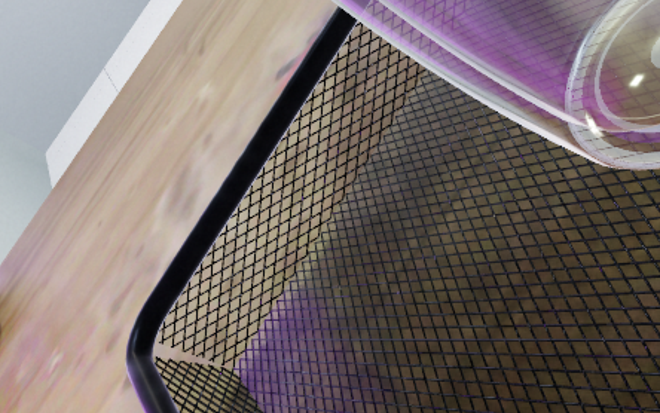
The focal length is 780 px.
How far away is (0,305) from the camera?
18.28 inches

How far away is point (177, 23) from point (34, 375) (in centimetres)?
22.4

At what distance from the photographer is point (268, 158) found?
0.23 meters

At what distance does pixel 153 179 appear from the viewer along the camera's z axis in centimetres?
37.4

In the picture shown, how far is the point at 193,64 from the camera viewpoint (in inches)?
16.22

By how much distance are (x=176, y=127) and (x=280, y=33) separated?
78mm

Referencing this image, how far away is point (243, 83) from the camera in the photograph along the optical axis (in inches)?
13.68

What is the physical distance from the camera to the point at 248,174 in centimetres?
22.2

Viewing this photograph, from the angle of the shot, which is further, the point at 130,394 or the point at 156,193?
the point at 156,193

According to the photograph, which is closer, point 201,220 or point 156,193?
point 201,220

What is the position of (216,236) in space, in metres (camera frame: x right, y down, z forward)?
(-0.033, 0.009, 0.224)

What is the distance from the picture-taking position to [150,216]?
1.160 feet

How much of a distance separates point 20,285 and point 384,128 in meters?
0.30

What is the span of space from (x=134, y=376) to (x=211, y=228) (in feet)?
0.15

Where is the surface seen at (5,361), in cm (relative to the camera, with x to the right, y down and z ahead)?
(-16.9, 8.0, 40.8)

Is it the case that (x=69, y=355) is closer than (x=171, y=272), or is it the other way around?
(x=171, y=272)

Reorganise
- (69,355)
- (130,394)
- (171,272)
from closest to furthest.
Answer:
1. (171,272)
2. (130,394)
3. (69,355)

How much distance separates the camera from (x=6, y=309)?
1.479ft

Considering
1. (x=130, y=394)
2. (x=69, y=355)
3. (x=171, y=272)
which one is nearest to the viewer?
(x=171, y=272)

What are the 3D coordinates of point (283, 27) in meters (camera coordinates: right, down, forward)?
(-0.021, -0.079, 0.344)

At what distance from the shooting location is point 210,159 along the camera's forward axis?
1.095 ft

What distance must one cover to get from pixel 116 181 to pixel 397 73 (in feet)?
0.75
